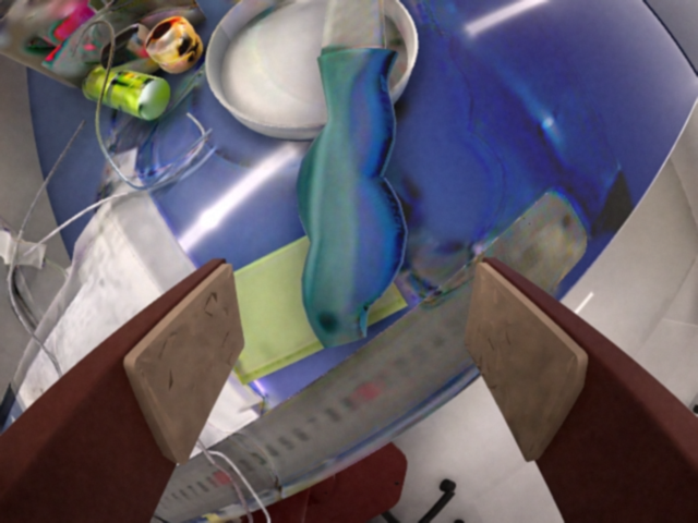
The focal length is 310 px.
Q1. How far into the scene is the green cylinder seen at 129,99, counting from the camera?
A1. Roughly 11.4 centimetres

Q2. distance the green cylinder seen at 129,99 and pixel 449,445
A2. Roughly 115.3 centimetres

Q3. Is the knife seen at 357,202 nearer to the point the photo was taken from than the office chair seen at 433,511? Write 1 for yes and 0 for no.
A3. 1

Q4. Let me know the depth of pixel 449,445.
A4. Roughly 89.5 centimetres

